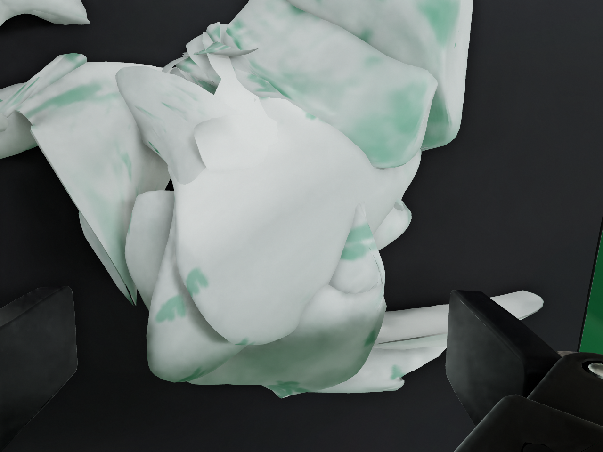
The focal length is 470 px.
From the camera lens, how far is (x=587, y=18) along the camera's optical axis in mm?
138

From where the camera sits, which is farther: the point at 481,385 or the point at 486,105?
the point at 486,105

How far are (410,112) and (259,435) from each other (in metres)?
0.127

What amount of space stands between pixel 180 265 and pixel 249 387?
0.308 feet

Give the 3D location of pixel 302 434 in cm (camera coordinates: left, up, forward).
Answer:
(0.0, -7.8, 17.4)

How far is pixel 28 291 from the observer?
13.5cm

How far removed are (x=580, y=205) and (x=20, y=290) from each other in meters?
0.181

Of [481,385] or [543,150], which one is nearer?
[481,385]

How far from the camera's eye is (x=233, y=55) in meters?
0.117

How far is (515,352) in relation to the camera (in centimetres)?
7.4

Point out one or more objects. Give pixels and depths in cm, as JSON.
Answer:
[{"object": "white cloth", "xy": [297, 271], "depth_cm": 9.6}]

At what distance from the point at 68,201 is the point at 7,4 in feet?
0.163

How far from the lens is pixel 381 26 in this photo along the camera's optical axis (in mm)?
104

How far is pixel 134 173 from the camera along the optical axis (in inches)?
4.31

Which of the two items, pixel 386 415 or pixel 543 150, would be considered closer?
pixel 543 150

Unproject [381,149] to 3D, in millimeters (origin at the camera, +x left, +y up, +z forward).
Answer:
(-19, 18, 112)

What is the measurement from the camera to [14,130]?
0.364 feet

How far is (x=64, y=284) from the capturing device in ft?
0.447
